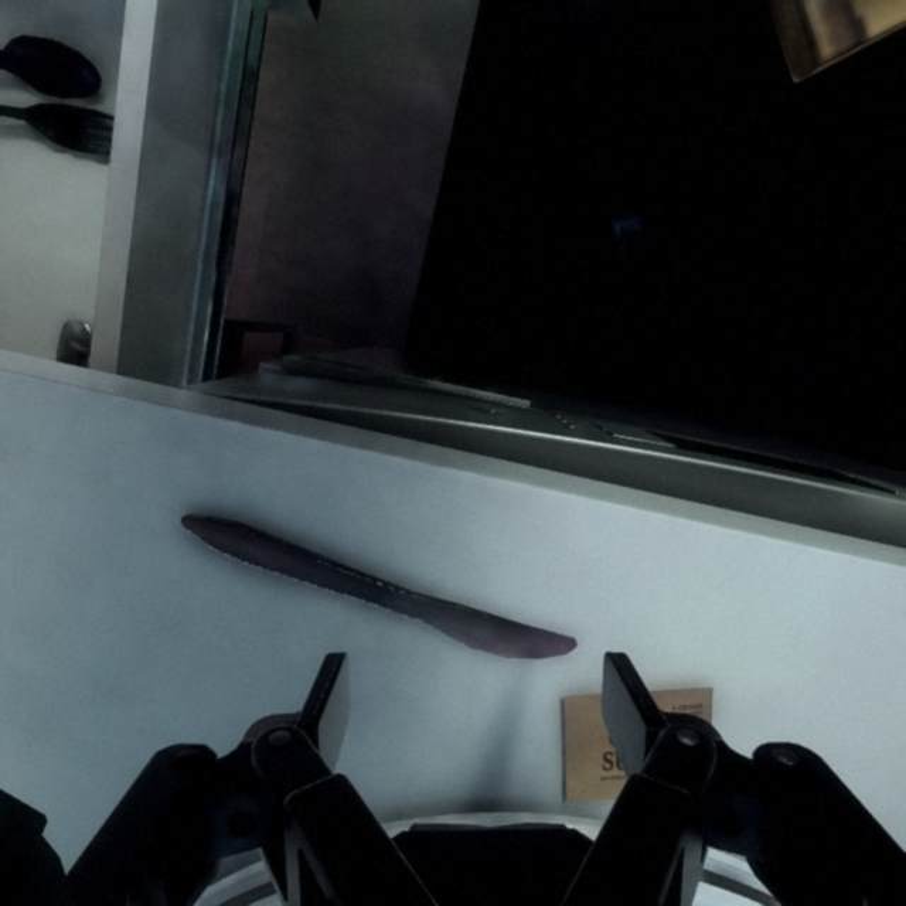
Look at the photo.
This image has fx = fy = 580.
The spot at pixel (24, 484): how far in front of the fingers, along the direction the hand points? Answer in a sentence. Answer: To be level with the spot at pixel (24, 484), the gripper must still advance 4.5 cm.
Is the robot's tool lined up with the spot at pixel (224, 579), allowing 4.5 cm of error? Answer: no
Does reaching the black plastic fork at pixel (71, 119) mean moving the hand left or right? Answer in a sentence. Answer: Horizontally, the black plastic fork at pixel (71, 119) is offset from the gripper to the left.
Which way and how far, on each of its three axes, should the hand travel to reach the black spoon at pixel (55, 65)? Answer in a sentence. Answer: In the tool frame, the black spoon at pixel (55, 65) is offset from the fingertips by 22.9 cm left, 25.6 cm up and 18.7 cm forward.
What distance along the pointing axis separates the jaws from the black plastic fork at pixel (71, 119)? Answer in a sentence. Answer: Projected onto the approach axis, the distance from the fingertips to the black plastic fork at pixel (71, 119) comes to 18.8 cm.
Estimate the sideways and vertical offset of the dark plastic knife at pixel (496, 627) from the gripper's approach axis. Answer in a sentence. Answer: Aligning the claw with the dark plastic knife at pixel (496, 627) in the gripper frame takes 1.0 cm right and 1.0 cm down.
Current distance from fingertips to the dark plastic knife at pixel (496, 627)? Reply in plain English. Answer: Straight-line range from the fingertips to the dark plastic knife at pixel (496, 627): 4.7 cm.
